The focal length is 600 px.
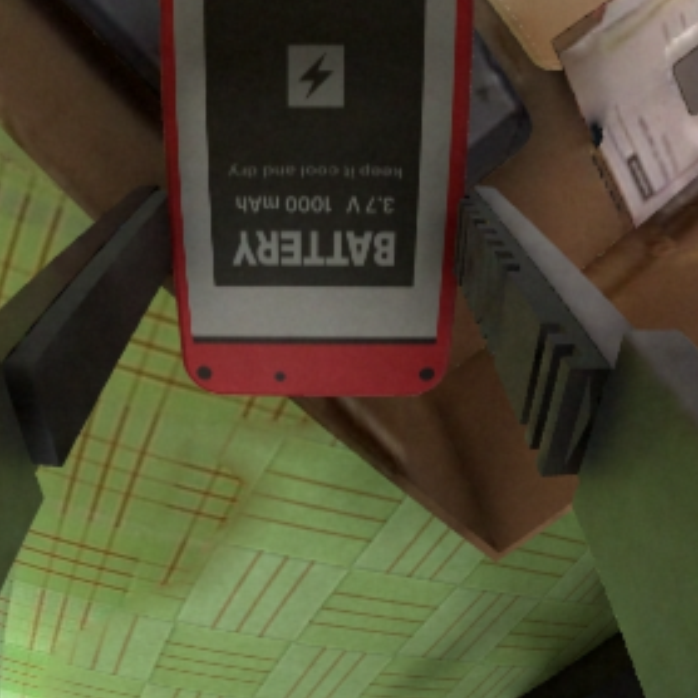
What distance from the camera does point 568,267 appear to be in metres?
0.066

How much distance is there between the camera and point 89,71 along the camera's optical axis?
12.0 centimetres

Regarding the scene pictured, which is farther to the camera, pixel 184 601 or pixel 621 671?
pixel 621 671

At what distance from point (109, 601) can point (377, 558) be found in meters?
0.120

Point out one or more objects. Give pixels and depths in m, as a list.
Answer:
- white printed paper (654,141): 0.175 m

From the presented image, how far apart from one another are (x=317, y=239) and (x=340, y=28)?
32 millimetres

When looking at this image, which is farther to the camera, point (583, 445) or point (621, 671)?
point (621, 671)

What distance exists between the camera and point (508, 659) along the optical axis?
314 mm

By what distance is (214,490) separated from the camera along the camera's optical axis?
0.215 metres

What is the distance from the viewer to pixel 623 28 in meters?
0.149

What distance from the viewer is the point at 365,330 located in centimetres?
9.8

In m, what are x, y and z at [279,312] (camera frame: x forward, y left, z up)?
(0.096, 0.011, 0.006)

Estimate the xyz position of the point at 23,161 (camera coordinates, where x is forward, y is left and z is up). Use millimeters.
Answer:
(150, 94, 53)

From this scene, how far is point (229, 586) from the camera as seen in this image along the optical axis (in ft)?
0.793

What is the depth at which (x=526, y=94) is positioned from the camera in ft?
0.536

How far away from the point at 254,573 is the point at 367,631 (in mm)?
73

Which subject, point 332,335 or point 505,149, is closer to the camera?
point 332,335

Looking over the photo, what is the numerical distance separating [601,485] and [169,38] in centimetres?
7.9
